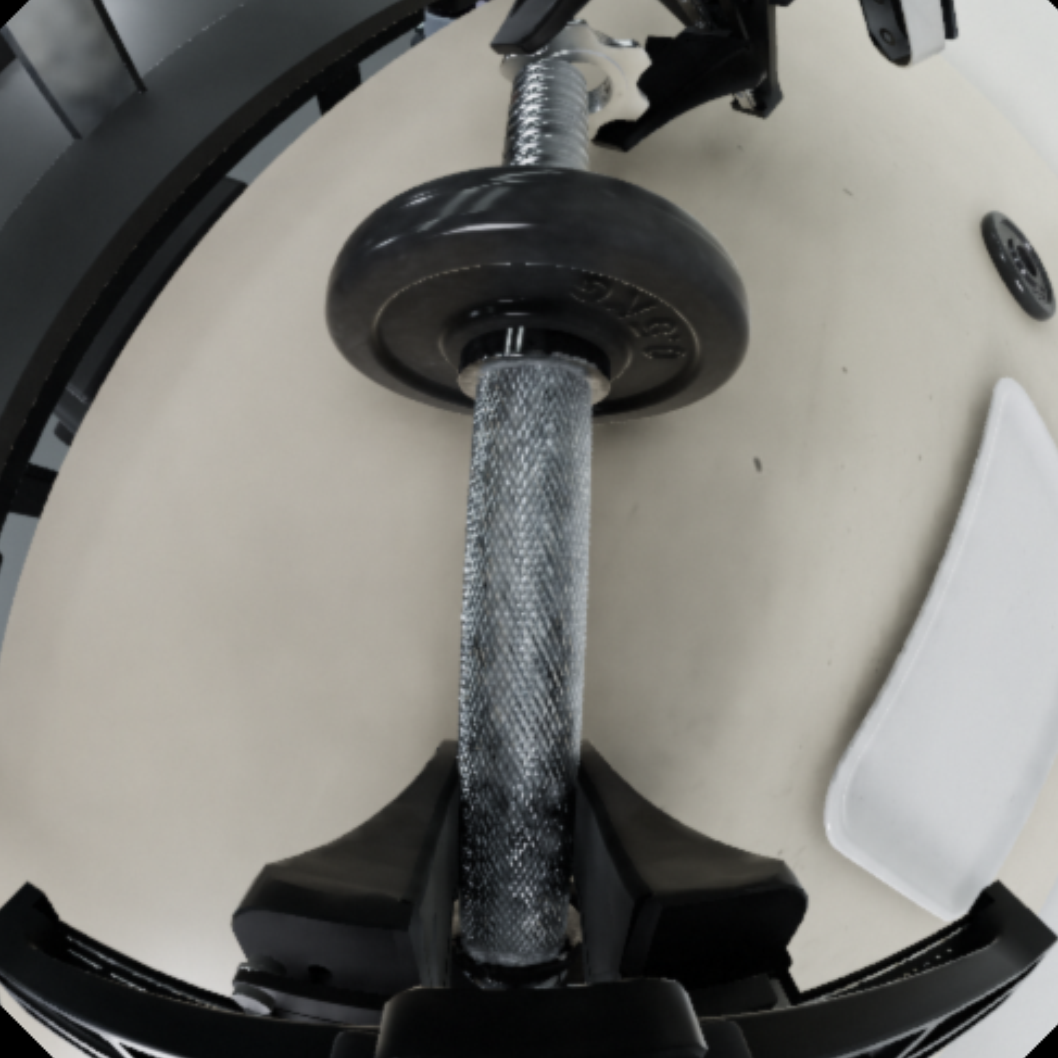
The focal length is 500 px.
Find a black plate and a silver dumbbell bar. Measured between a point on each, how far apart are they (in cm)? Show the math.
Black plate: pixel (663, 316), depth ≈ 8.7 cm
Silver dumbbell bar: pixel (507, 574), depth ≈ 8.9 cm
Difference in the image plane ≈ 5.6 cm
Depth difference = 8.9 - 8.7 = 0.2 cm
Distance = sqrt(difference in the image plane^2 + depth difference^2) = sqrt(5.6^2 + 0.2^2) = 5.6 cm
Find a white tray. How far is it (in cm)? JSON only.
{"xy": [946, 800], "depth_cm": 15.6}
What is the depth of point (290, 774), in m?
0.129
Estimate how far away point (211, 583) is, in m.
0.133
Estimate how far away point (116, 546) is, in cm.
12.9
